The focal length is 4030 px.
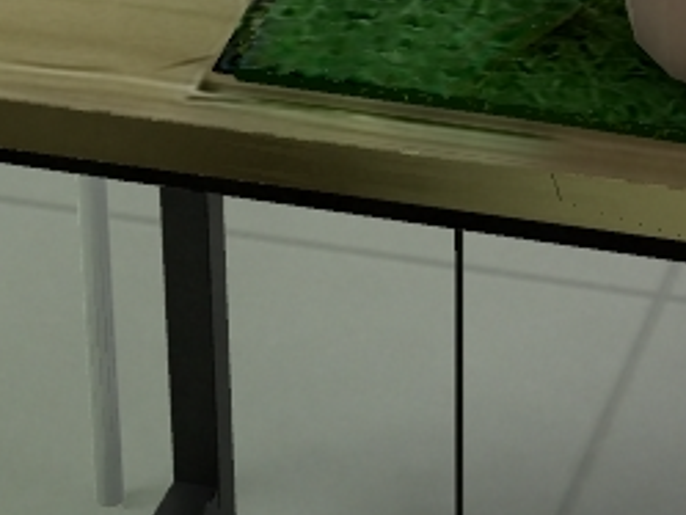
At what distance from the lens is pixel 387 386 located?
2.84 metres

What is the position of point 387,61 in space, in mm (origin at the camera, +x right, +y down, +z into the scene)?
(19, -83, 1701)

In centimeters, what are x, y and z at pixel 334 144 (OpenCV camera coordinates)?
(-0.3, -4.6, 166.0)

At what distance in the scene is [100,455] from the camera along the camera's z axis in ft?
8.86

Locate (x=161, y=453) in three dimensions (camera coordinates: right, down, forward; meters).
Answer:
(-0.124, 0.134, 2.774)

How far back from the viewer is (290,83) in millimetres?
1694

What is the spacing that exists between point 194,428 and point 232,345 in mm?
430

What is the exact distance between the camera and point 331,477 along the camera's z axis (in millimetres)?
2744

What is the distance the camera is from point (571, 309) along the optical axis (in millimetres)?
2918

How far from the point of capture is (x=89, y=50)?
1731mm

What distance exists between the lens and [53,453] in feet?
9.11

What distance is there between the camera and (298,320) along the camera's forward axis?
2913 millimetres

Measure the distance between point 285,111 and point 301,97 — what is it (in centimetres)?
1.3

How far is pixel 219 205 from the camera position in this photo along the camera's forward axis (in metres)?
2.39

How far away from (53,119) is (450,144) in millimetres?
170

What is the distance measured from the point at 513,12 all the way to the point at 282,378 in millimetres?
1137
